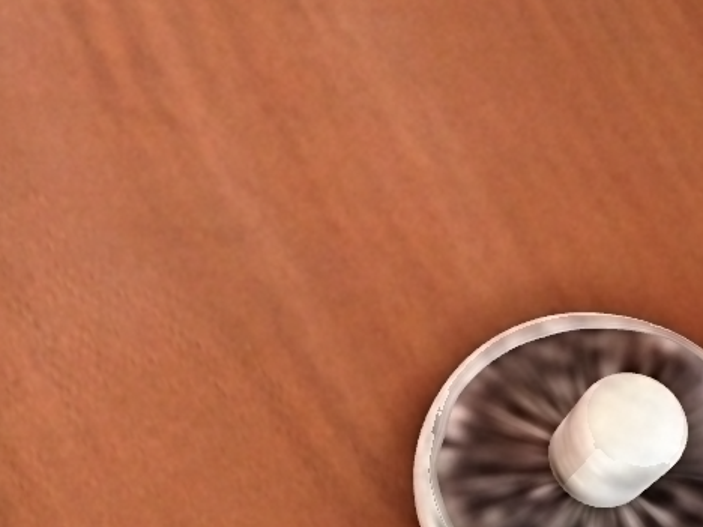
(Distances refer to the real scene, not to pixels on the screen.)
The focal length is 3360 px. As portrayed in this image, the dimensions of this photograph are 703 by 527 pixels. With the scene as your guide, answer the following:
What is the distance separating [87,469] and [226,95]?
0.197 feet

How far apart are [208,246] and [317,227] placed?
0.016m

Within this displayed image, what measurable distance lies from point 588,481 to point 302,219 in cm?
6.3

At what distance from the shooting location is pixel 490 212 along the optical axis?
46.7 cm

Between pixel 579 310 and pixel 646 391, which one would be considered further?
pixel 579 310

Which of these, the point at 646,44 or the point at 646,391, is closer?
the point at 646,391

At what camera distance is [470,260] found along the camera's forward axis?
46.4cm

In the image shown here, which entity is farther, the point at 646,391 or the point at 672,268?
the point at 672,268

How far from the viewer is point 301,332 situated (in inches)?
17.95

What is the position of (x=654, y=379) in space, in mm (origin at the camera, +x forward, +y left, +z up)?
(439, -40, -15)

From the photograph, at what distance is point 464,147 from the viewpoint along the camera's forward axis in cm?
47.1

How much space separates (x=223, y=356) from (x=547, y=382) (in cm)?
4.6

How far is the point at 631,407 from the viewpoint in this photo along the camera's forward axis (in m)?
0.420

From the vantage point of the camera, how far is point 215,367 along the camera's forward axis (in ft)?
1.484

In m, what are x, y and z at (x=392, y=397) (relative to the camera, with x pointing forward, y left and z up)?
(0.453, -0.006, -0.018)

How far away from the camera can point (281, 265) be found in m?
0.460

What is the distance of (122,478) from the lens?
1.456ft

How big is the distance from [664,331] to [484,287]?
0.100ft

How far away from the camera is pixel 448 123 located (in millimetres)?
473

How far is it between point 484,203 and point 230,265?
0.122 ft

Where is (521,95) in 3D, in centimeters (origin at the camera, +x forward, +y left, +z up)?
(47.6, -2.4, 2.4)
